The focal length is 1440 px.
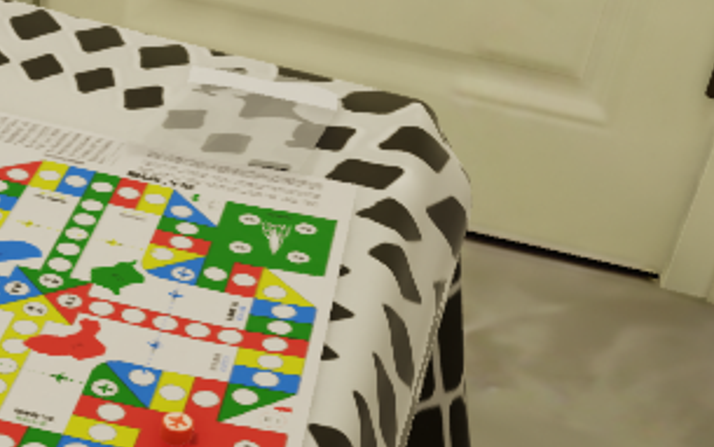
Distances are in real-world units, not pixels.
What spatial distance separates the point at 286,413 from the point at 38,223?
16.4cm

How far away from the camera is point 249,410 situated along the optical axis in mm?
553

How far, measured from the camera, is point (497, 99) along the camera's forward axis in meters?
1.698

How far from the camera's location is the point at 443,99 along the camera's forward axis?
170.3 cm

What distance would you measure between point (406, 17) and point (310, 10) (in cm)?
11.1

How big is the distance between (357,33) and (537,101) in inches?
8.80

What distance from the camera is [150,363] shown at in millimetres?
571

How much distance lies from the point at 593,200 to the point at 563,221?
0.045 m

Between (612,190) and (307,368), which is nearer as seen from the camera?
(307,368)

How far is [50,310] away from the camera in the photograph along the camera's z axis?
588mm

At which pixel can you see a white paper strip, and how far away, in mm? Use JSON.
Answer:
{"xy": [328, 99], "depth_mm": 796}

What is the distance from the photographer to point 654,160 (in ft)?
5.617

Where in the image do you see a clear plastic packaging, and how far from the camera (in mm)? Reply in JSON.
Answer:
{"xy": [204, 120], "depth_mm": 759}

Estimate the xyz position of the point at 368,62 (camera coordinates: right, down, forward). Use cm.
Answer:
(1.3, -19.0, 169.6)

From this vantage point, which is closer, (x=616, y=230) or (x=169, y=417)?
(x=169, y=417)

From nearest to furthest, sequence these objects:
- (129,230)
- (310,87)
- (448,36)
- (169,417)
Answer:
(169,417)
(129,230)
(310,87)
(448,36)

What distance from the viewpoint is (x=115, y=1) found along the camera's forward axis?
5.531ft

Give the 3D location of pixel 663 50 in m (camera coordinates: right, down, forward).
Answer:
(0.341, -0.194, 1.647)

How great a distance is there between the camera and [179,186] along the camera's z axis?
2.295ft
